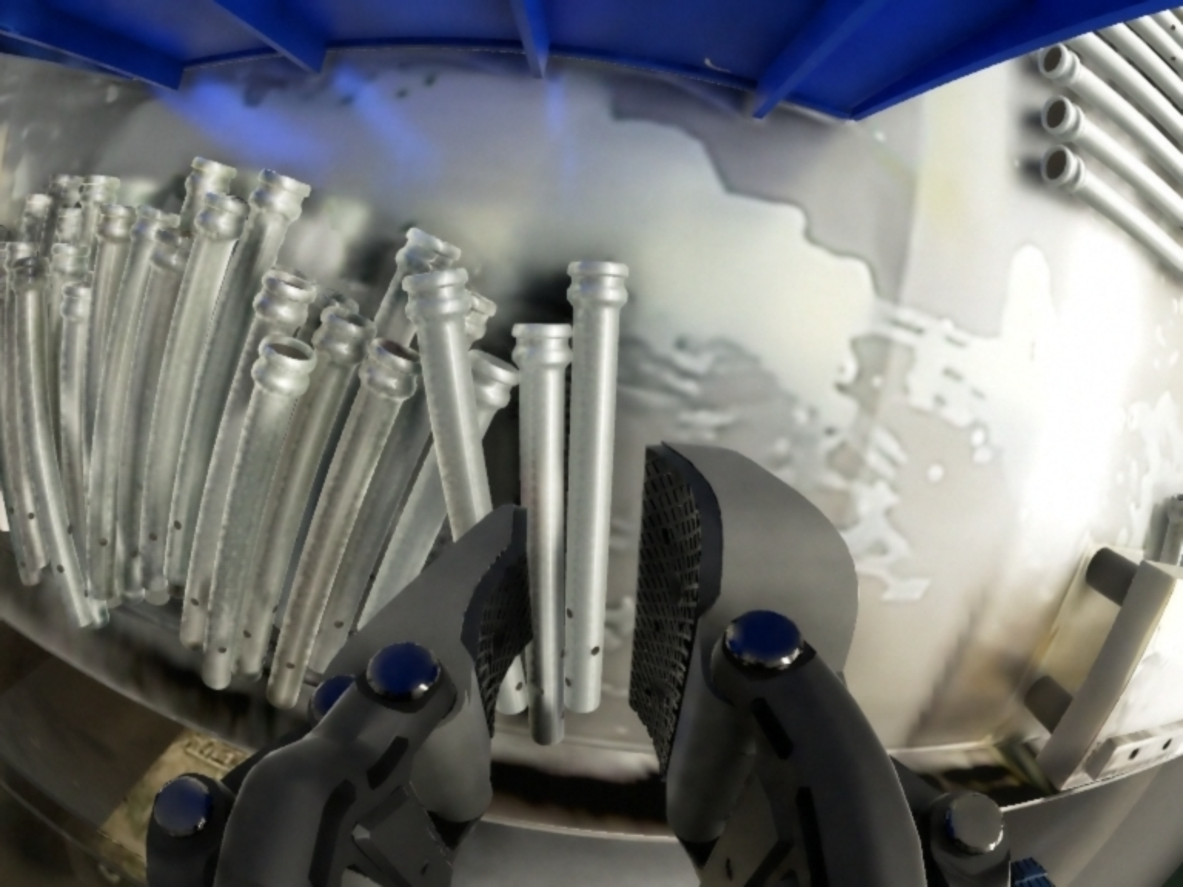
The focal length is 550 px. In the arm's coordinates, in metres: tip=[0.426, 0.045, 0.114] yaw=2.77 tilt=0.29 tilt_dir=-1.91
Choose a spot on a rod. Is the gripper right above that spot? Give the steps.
Rod: at (34, 415)
Spot straight below the gripper: (586, 479)
Offset right in the picture ~ -0.178 m
Offset up in the picture ~ 0.022 m
Picture right, in the arm's axes = (cos(yaw), sin(yaw)) = (cos(2.77), sin(2.77)) = (-0.932, 0.363)
Picture up, in the arm's axes = (-sin(yaw), cos(yaw)) = (-0.363, -0.932)
Move = offset right * picture right + offset up * picture up = -0.178 * (-0.932, 0.363) + 0.022 * (-0.363, -0.932) = (0.158, -0.085) m
Goal = tip + move = (0.426, 0.045) + (0.158, -0.085) = (0.584, -0.040) m
Length of the move = sqrt(0.158**2 + (-0.085)**2) = 0.179 m
Lined up (within 0.02 m)? 0.179 >= 0.02, so no
